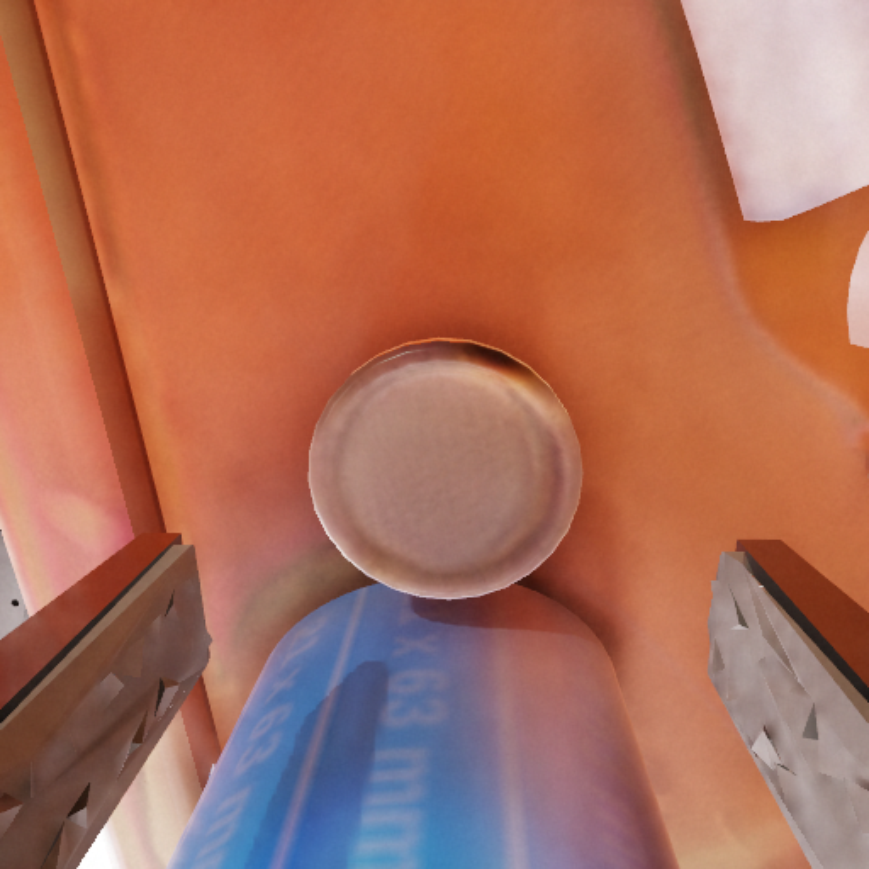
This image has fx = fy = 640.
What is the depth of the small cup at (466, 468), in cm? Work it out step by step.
Real size ≈ 4.0 cm
Edges: (308, 468), (582, 468)
Size in the image = 582 − 308 = 274 px
Depth = focal length × real size / size in the image = 640 × 4.0 / 274 = 9.3 cm
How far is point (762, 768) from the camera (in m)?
0.056
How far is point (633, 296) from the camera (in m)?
0.111
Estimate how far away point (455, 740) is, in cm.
8.4
